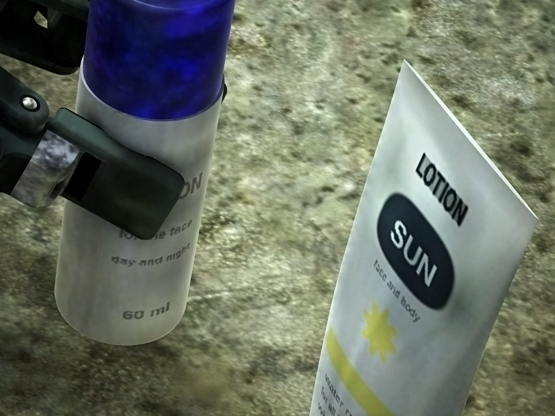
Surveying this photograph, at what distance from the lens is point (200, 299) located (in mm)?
665

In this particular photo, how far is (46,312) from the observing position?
65.0 centimetres

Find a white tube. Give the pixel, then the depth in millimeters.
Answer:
(427,226), 498 millimeters

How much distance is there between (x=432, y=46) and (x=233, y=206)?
0.122 m

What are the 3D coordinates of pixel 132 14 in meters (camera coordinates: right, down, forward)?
(-0.035, -0.047, 0.537)

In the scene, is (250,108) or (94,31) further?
(250,108)

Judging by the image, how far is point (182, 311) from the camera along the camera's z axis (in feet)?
2.033

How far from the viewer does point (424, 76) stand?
0.768 meters

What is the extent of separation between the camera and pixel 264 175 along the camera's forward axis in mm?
713

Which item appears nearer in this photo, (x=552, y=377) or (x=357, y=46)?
(x=552, y=377)

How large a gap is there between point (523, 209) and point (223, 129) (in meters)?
0.269

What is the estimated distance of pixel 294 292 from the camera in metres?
0.674

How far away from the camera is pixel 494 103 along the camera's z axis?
763 millimetres

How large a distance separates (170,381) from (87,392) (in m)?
0.025

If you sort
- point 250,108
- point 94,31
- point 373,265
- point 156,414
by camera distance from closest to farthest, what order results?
point 373,265 < point 94,31 < point 156,414 < point 250,108

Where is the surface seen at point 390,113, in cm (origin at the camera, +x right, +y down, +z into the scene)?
(2.6, -2.2, 50.9)

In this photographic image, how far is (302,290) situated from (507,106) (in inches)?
5.05

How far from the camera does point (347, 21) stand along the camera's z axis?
785 mm
